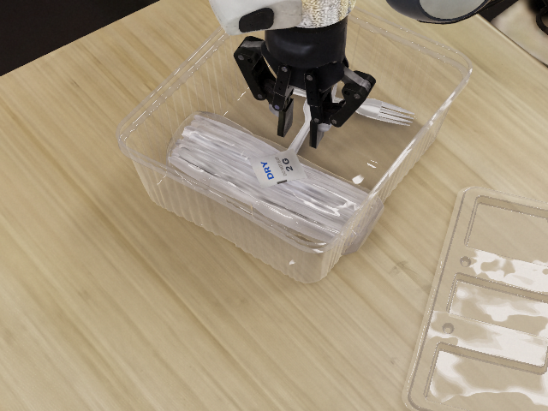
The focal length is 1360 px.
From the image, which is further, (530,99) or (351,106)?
(530,99)

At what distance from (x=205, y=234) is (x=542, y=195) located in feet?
1.085

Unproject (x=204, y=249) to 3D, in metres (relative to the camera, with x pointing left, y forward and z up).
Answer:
(0.065, 1.272, -0.041)

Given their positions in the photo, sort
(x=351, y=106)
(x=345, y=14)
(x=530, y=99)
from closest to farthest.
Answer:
(x=345, y=14) → (x=351, y=106) → (x=530, y=99)

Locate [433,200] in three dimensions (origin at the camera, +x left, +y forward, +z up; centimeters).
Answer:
(-15.5, 131.7, 0.5)

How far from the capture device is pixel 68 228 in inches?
50.61

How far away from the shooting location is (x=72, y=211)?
51.11 inches

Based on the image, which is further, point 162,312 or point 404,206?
point 404,206

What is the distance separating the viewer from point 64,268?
1.255 meters

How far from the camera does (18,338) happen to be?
120.3cm

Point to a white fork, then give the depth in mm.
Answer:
(372,110), 1388 mm

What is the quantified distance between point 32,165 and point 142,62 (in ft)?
0.583

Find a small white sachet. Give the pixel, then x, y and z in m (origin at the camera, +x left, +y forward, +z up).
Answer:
(288,164), at (-0.014, 1.283, 0.038)

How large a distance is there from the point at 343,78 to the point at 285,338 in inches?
9.65

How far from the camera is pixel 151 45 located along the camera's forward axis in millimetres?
1449

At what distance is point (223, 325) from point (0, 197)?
0.262m

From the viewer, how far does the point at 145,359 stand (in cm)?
119.2

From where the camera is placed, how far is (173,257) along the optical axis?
126.6 cm

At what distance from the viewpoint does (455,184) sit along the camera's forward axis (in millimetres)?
1332
